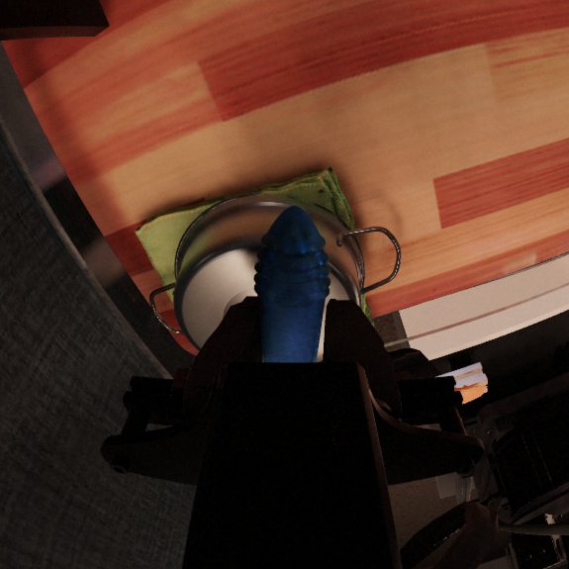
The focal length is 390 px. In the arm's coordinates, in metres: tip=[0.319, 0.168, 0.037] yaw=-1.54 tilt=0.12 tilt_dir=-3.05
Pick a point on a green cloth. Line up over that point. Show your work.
Green cloth: at (157, 231)
Spot straight below the gripper: (291, 285)
Error right in the picture ≈ -0.065 m
Error up in the picture ≈ 0.009 m
Picture right, in the arm's axes = (cos(yaw), sin(yaw)) = (cos(-1.54), sin(-1.54)) = (0.031, -1.000)
Picture up, in the arm's axes = (-sin(yaw), cos(yaw)) = (1.000, 0.031)
Move = error right × picture right + error up × picture up = -0.065 × (0.031, -1.000) + 0.009 × (1.000, 0.031) = (0.007, 0.065) m
New position = tip + move = (0.319, 0.168) + (0.007, 0.065) = (0.326, 0.233) m
Length of the move = √(0.007² + 0.065²) = 0.065 m
Already lined up (within 0.02 m)? 0.065 ≥ 0.02, so no
